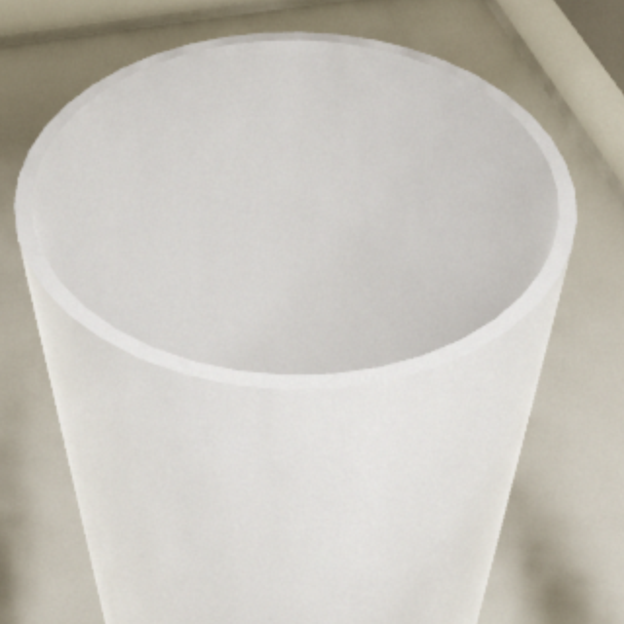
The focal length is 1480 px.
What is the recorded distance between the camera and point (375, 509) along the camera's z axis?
0.168 metres

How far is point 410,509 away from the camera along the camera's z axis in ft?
0.560

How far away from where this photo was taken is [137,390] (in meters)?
0.158

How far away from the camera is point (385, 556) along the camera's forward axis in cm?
17.6

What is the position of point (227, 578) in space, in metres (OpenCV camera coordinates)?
(-0.010, 0.031, 0.177)

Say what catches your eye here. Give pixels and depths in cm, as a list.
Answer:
- cup (398, 272): 21.7 cm

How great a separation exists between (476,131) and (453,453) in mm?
47

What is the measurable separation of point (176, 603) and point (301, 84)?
0.231 feet

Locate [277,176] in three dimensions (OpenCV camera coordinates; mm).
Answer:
(-5, -19, 211)

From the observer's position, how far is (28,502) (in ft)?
0.931

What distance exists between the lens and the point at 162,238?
0.210 meters

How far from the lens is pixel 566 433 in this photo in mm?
299

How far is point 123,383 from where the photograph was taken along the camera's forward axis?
15.9 cm
